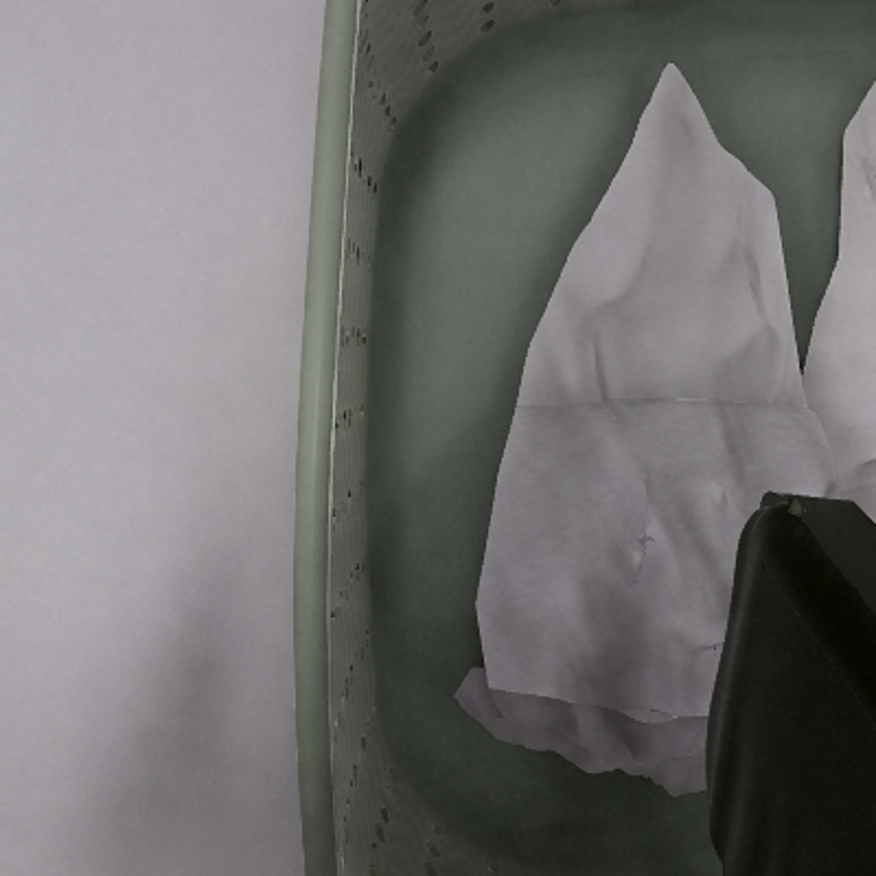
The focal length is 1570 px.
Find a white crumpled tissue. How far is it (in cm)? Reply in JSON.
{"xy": [631, 487], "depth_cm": 19.3}
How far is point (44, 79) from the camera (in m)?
0.21
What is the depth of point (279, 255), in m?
0.22
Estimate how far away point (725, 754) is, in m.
0.09
